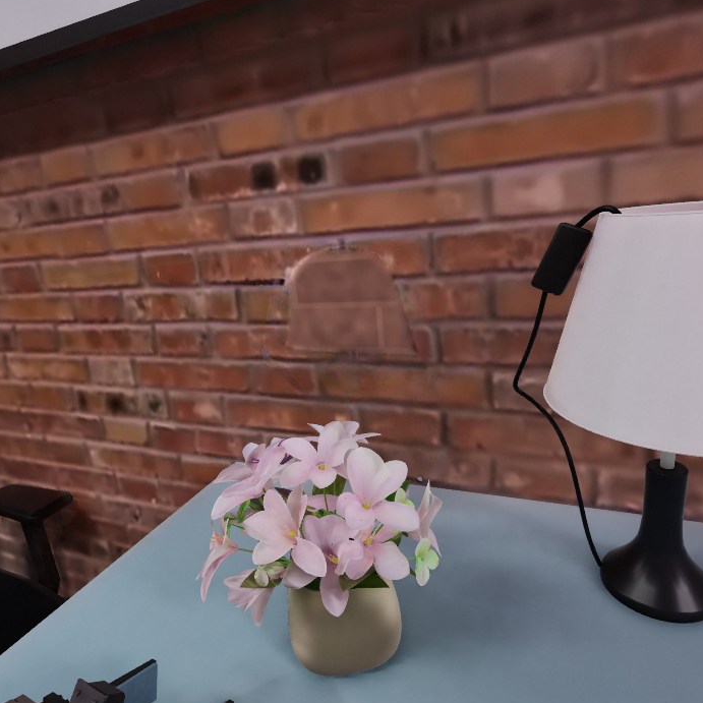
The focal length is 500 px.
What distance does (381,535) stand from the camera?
41.0 centimetres

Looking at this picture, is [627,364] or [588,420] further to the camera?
[588,420]

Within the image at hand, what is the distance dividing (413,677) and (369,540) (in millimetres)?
129

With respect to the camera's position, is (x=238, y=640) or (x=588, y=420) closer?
(x=588, y=420)

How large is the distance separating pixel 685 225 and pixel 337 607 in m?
0.366

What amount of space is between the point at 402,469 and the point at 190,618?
0.996 ft

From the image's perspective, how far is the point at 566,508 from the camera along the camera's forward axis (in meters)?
0.629

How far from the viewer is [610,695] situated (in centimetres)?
39.1

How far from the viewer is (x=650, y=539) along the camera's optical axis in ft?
1.551

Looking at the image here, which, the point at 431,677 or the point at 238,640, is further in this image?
the point at 238,640

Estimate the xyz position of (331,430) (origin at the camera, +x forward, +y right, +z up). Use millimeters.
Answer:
(430, -18, -69)

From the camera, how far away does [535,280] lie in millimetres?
448

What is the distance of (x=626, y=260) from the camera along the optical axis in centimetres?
38.1

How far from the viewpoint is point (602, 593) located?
0.491 m

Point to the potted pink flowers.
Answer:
(366, 631)

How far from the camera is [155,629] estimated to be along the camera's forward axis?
0.493 meters

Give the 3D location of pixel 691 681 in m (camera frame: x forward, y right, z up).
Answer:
(0.397, 0.269, -0.261)

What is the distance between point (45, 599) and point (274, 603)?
723 mm
